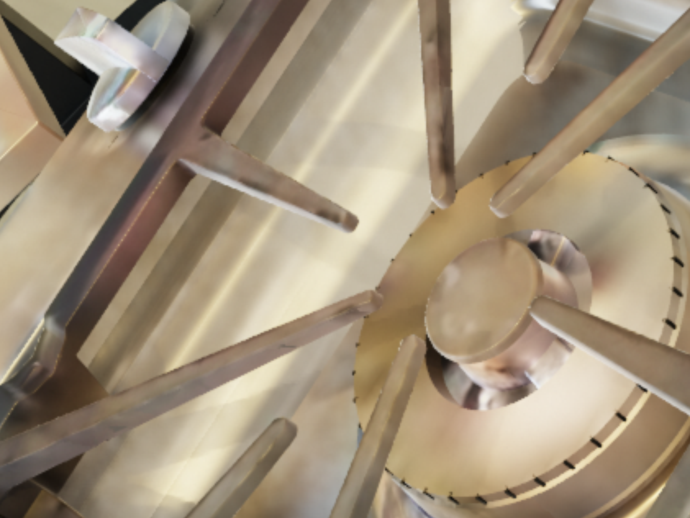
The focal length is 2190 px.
Depth to the spot at (218, 361), please. Answer in inches.
25.2 in.
The spot at (135, 72) and the spot at (61, 168): distance? Answer in inches.
3.1 in.
How far apart, point to point, are the spot at (407, 351) and the spot at (218, 361)? Answer in inches.
2.9 in.
Find the depth of the spot at (500, 441). Answer in inches.
23.9 in.
depth from camera for the spot at (407, 351)
Answer in inches.
23.3 in.
How far back from the lens is the spot at (135, 72)? Answer in inches.
29.8 in.
How much distance separates the camera from the spot at (61, 168)? Answer in inches.
32.4 in.
